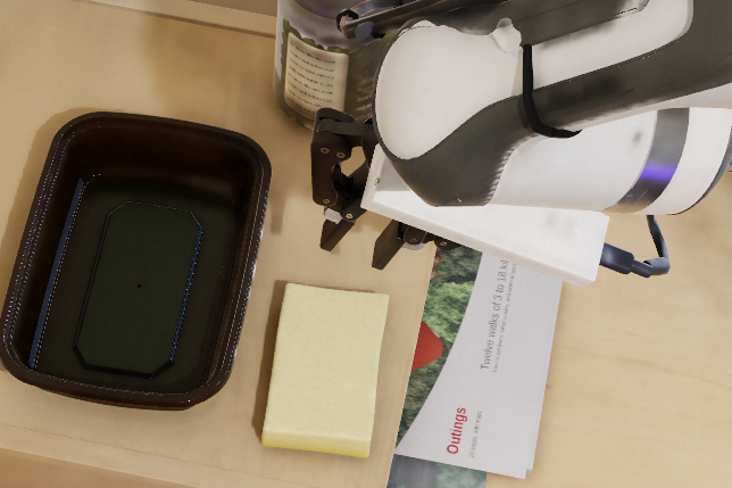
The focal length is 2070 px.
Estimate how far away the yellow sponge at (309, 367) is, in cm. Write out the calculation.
Real size ≈ 6.6 cm
Opposite edges: (272, 363), (377, 376)
Size in pixels = √((377 − 272)² + (376 − 363)²) = 106 px
Depth = focal length × real size ÷ size in pixels = 2070 × 6.6 ÷ 106 = 128.9 cm
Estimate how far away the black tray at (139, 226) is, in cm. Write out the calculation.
Real size ≈ 15.0 cm
Opposite edges: (22, 234), (251, 287)
Size in pixels = √((251 − 22)² + (287 − 234)²) = 235 px
Depth = focal length × real size ÷ size in pixels = 2070 × 15.0 ÷ 235 = 132.1 cm
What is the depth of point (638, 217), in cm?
145.5
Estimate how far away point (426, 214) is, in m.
1.080
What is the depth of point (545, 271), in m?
1.113
